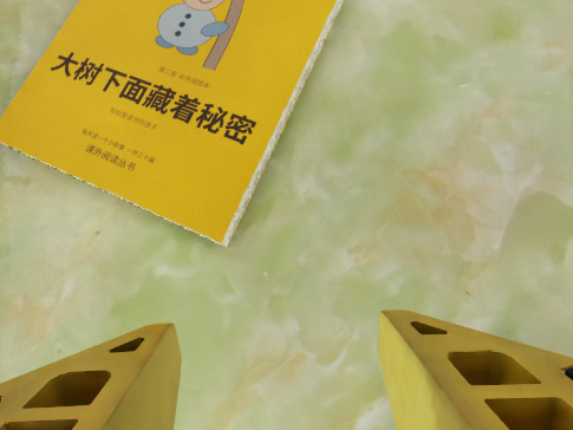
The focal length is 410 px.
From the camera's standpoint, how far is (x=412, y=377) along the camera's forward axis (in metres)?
0.08

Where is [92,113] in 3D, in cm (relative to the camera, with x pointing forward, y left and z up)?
(20.2, 10.1, 5.3)

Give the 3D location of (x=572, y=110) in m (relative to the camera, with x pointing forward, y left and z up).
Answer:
(0.202, -0.138, 0.052)

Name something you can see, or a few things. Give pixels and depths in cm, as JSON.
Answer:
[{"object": "yellow book", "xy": [131, 86], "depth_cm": 20.4}]

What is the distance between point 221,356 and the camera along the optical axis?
0.19m

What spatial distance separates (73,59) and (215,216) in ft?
0.40

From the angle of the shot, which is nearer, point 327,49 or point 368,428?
point 368,428

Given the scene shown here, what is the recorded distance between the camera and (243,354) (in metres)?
0.19

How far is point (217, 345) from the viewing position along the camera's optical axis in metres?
0.19

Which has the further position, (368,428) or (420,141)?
(420,141)

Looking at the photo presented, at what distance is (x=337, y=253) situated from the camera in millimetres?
195

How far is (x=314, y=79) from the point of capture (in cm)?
21.5

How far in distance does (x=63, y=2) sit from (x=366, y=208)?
22.6 centimetres

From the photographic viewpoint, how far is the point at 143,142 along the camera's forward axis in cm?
19.7

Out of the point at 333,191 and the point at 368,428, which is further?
the point at 333,191

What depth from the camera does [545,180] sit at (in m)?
0.20

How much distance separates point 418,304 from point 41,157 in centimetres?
19.4

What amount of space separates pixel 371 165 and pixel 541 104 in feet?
0.29
